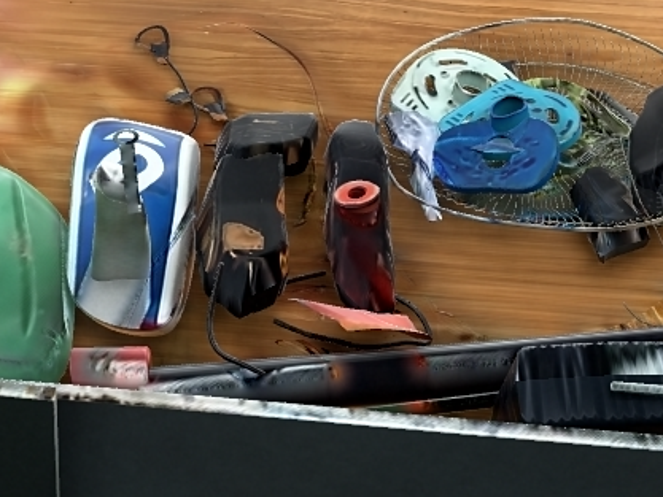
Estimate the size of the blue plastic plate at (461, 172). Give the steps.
Actual size ≈ 12.9 cm
Opposite edges: (432, 155), (559, 155)
Size in the image = 559 - 432 = 127 px
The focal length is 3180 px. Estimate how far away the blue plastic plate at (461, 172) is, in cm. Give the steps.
Distance from the camera = focal length * actual size / size in the image = 3180 * 12.9 / 127 = 323.0 cm
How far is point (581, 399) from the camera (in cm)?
279.6
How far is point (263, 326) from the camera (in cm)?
297.9
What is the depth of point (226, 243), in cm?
297.2
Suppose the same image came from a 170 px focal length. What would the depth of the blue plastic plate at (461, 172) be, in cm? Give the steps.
Distance from the camera = focal length * actual size / size in the image = 170 * 12.9 / 127 = 17.3 cm
